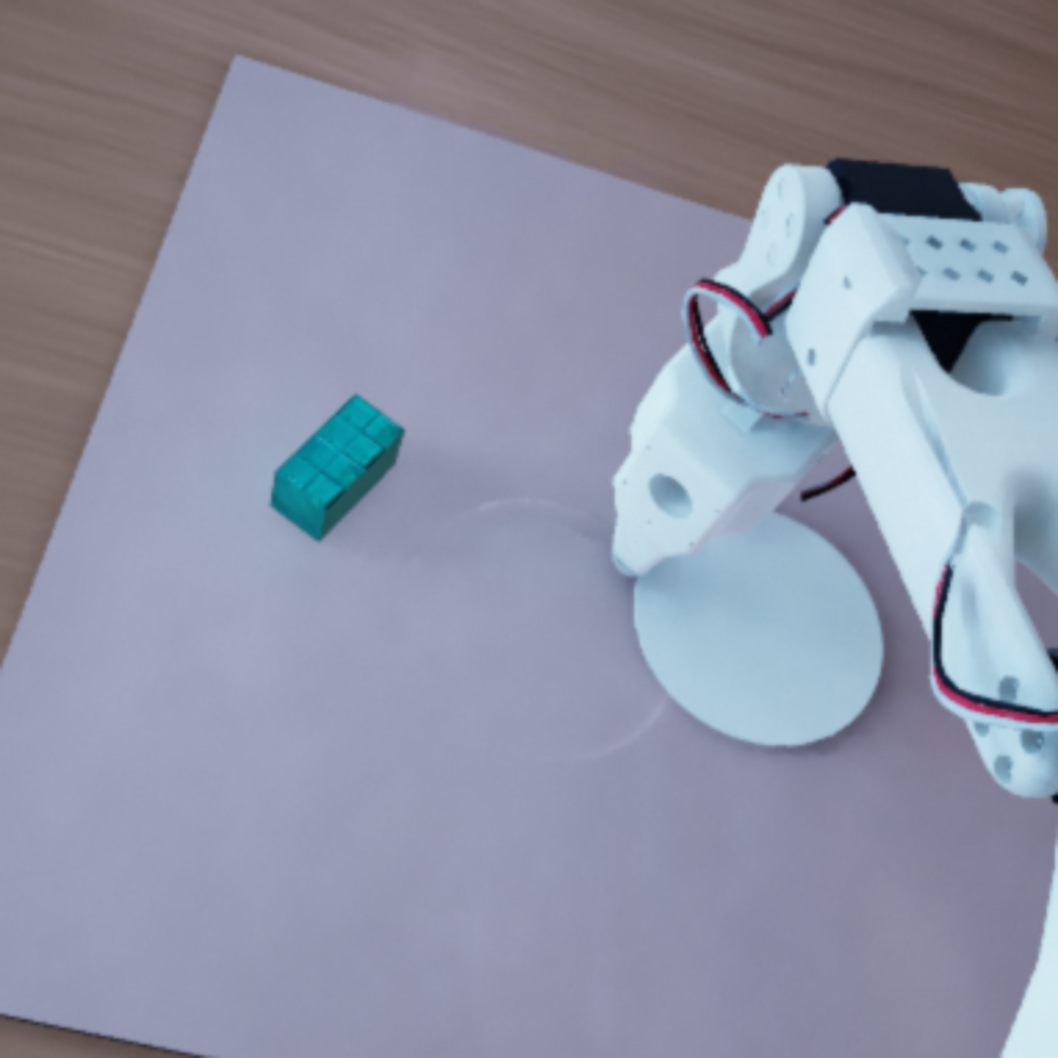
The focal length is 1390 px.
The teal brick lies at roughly 420 millimetres from the camera.
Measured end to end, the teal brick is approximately 44 millimetres.
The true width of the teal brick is 26 millimetres.
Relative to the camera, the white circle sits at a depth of 461 millimetres.
